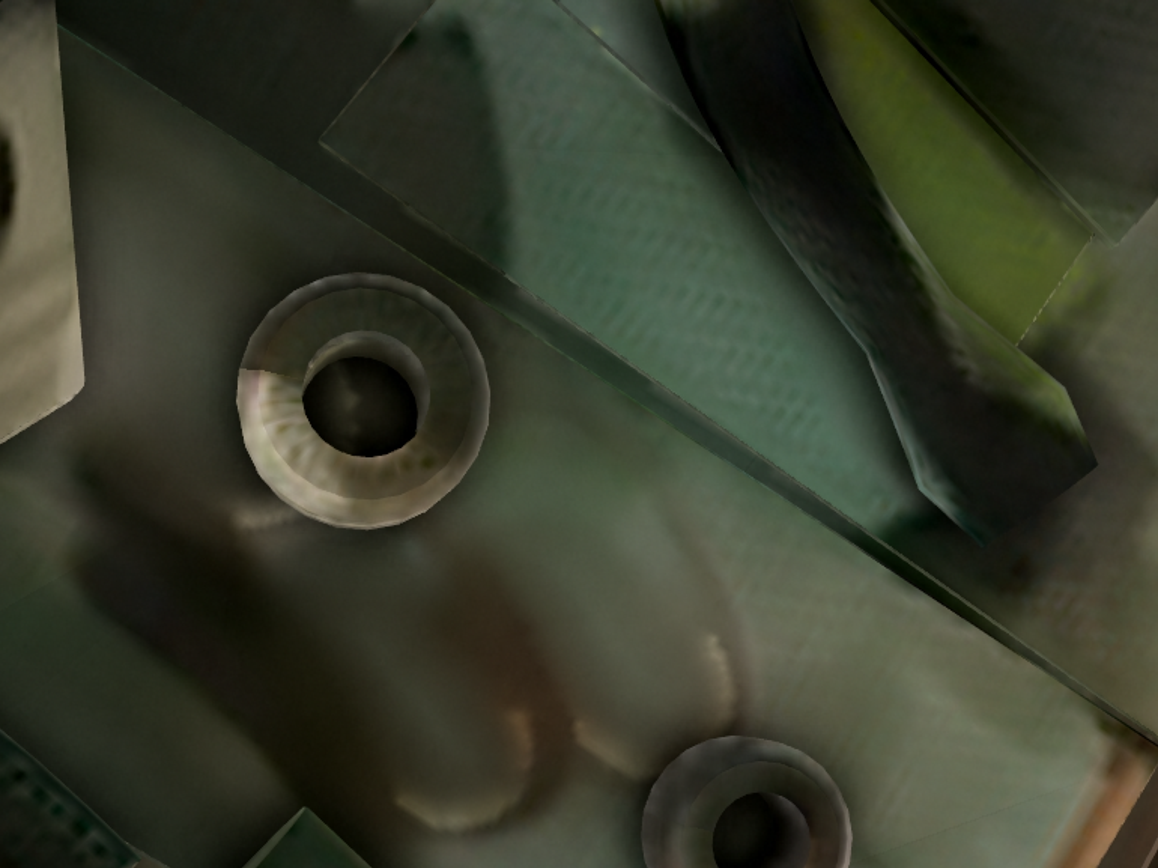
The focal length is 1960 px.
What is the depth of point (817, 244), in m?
0.207
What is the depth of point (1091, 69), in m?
0.215
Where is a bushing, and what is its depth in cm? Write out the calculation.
Location: (424, 354)
Edges: (340, 275), (387, 526)
Span in pixels = √((387 - 340)² + (526 - 275)²) = 255 px
Actual span ≈ 2.4 cm
Distance from the camera = focal length × actual span / span in pixels = 1960 × 2.4 / 255 = 18.4 cm
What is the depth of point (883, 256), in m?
0.208
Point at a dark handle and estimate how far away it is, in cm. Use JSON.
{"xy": [990, 438], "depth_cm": 20.6}
